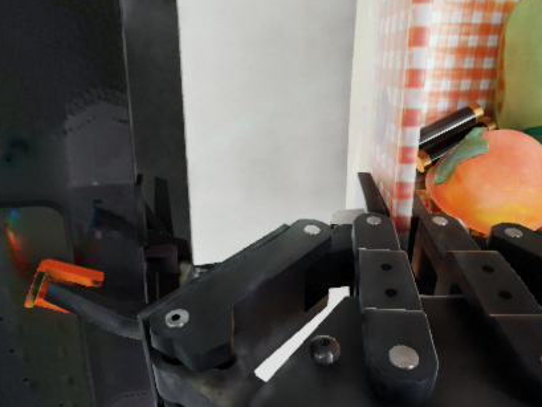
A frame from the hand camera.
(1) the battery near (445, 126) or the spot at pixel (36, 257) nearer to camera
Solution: Closer: the battery near (445, 126)
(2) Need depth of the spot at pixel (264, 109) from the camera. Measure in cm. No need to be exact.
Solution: Depth: 25 centimetres.
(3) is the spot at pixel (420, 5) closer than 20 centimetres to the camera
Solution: yes
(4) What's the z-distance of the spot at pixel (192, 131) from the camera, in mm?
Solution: The depth is 244 millimetres.
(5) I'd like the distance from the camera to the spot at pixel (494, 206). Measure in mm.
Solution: I'd say 183 millimetres.
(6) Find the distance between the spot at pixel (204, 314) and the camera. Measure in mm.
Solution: Estimated at 90 millimetres.
